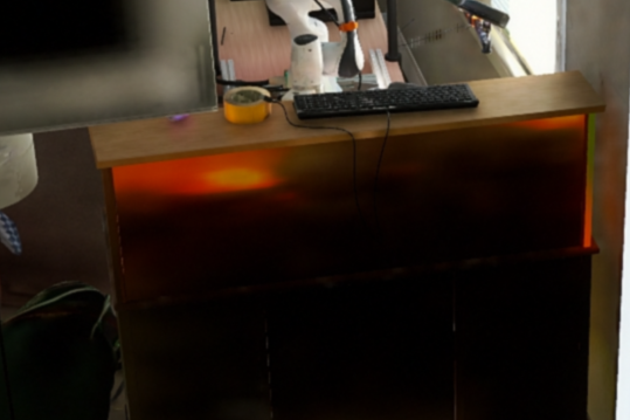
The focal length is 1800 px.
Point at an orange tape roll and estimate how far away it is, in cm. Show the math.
Pixel: (249, 110)
Opposite edges: (223, 105), (270, 105)
Span in the image = 270 - 223 = 47 px
Physical span ≈ 11.7 cm
Depth = focal length * physical span / span in the image = 1800 * 11.7 / 47 = 448.1 cm
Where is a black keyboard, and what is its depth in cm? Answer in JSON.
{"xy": [450, 98], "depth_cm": 446.7}
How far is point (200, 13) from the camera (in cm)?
414.5
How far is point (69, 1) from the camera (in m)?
4.082
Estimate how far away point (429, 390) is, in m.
4.819
